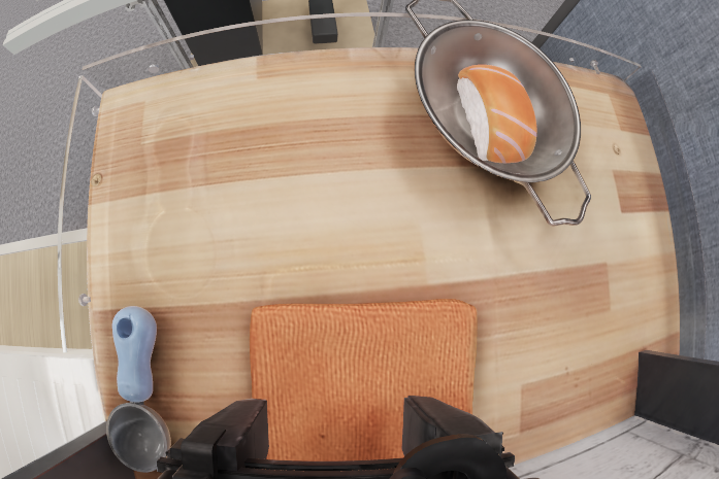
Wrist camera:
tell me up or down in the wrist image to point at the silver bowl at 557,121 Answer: Shift up.
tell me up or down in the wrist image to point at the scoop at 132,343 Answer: Shift up.
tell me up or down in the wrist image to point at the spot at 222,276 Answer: Shift up.
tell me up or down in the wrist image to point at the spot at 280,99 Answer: Shift up.
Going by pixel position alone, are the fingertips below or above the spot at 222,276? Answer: The fingertips appear below the spot at 222,276 in the picture.
